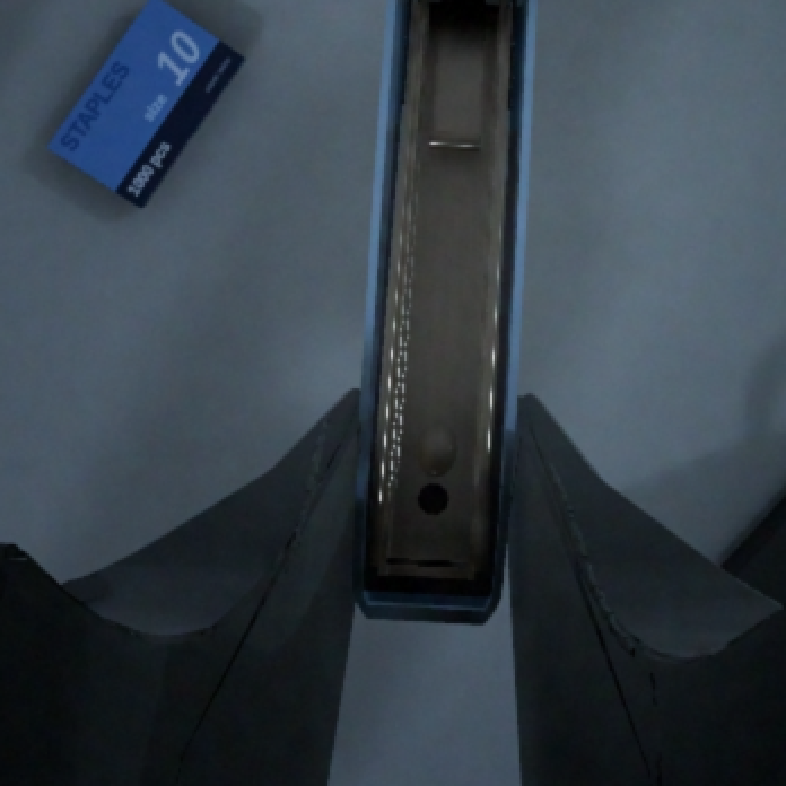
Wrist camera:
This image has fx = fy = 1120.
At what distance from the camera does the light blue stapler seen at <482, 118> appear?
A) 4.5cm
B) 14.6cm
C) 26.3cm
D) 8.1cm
B)
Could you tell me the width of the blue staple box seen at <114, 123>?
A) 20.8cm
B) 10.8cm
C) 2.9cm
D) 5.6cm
C)
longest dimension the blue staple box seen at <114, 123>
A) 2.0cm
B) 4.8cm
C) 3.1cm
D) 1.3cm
B)
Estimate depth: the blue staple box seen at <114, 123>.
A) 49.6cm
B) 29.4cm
B)
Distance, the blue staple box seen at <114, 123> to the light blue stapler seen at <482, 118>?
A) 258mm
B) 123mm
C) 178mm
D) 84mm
C)
